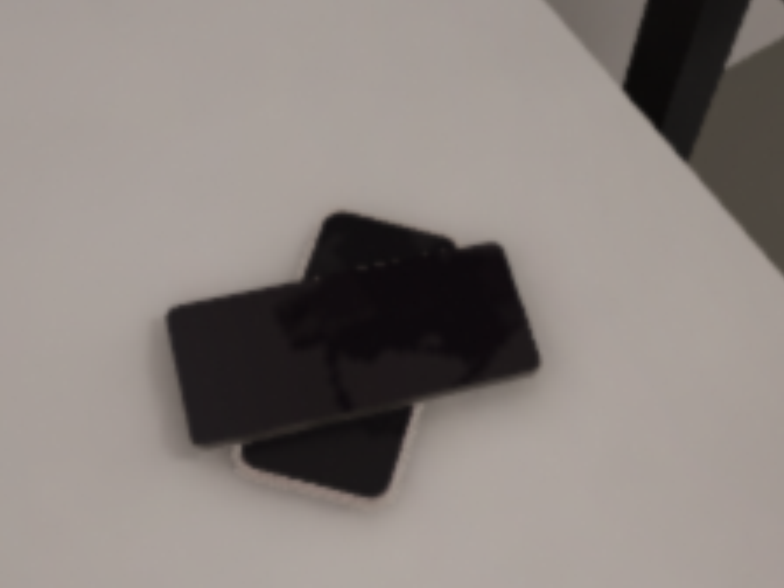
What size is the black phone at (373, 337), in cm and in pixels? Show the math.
True size ≈ 16.6 cm
Edge pixels: (179, 381), (524, 304)
Size in pixels = sqrt((524 - 179)^2 + (381 - 304)^2) = 353 px
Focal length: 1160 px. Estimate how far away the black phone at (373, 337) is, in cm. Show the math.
Depth = focal length * true size / size in pixels = 1160 * 16.6 / 353 = 54.5 cm
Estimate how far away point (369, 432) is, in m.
0.536
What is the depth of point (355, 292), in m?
0.556
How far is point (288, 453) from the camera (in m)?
0.529
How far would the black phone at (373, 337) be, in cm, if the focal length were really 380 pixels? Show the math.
Depth = focal length * true size / size in pixels = 380 * 16.6 / 353 = 17.9 cm
